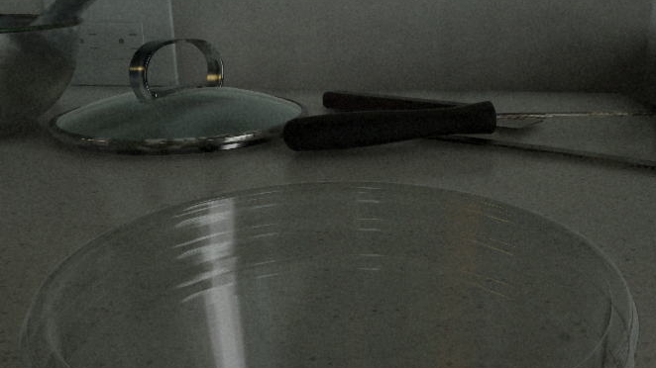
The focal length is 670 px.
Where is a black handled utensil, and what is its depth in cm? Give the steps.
Pixel: (402, 128)
Edges: (481, 102), (483, 134)
Span in the image = √((483 − 481)² + (134 − 102)²) = 32 px
True span ≈ 2.1 cm
Distance = focal length × true span ÷ span in the image = 670 × 2.1 ÷ 32 = 44.0 cm
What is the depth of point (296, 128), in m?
0.397
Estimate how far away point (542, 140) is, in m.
0.441
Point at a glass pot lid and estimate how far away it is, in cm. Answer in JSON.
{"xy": [219, 122], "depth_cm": 42.1}
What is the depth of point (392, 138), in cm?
41.4
